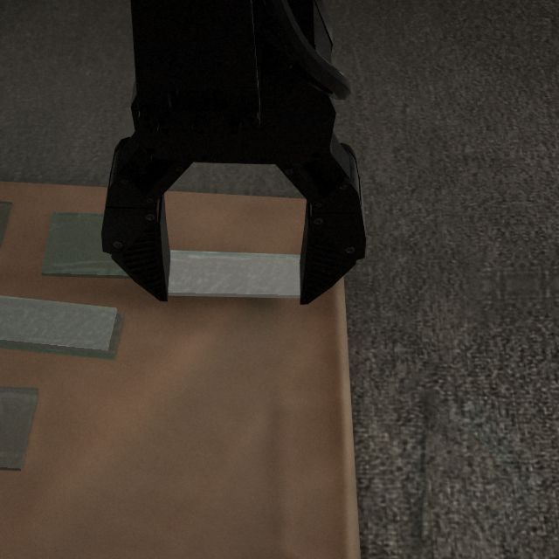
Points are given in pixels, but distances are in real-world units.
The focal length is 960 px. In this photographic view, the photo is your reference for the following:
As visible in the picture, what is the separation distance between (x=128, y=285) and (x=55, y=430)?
94mm

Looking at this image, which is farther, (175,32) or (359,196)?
(359,196)

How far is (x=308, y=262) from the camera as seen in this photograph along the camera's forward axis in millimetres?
483

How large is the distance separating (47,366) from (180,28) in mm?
248

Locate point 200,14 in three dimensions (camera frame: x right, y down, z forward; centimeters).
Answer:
(-2.4, -8.2, 29.7)

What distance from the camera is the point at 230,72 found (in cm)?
31.7

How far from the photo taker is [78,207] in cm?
56.2

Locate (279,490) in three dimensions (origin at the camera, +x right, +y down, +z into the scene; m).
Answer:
(0.000, 0.102, 0.463)

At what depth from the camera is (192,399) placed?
0.490 metres

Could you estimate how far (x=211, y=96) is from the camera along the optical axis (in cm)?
37.3

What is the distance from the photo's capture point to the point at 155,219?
0.457 meters

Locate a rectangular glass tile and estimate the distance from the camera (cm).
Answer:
(232, 277), 51.7 cm

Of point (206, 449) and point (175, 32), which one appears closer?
point (175, 32)

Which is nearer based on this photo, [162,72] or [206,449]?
[162,72]

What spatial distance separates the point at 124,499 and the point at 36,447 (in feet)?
0.171

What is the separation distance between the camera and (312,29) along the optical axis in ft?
1.226

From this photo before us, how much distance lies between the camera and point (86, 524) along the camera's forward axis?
0.448 metres

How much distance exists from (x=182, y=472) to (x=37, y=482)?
2.73 inches
